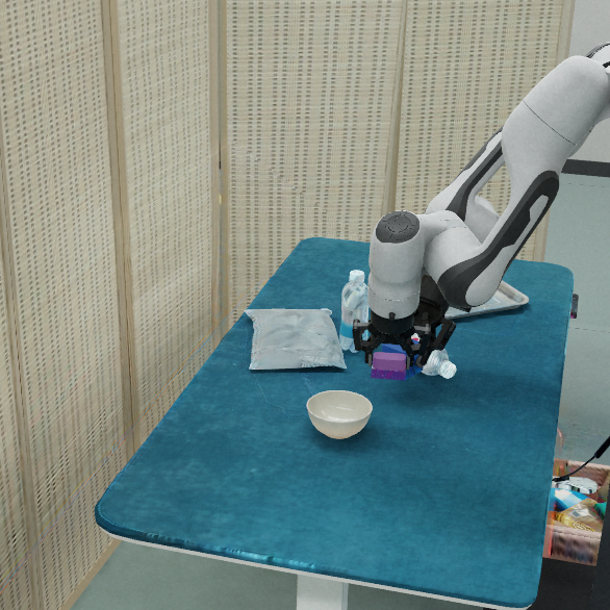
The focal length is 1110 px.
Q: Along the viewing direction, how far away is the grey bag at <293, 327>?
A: The grey bag at <293, 327> sits about 7.8 ft away.
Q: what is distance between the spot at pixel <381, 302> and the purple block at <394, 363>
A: It comes to 0.6 ft.
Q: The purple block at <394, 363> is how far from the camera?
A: Approximately 6.6 ft.
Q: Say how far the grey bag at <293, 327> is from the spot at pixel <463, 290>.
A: I'd say 2.2 ft.
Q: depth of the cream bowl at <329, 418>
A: Close to 6.7 ft.
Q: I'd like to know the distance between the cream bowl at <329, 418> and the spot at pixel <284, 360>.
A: Somewhere around 0.8 ft.
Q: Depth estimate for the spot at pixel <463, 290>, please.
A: Approximately 5.8 ft.
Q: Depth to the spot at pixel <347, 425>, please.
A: The camera is 6.4 ft from the spot at pixel <347, 425>.
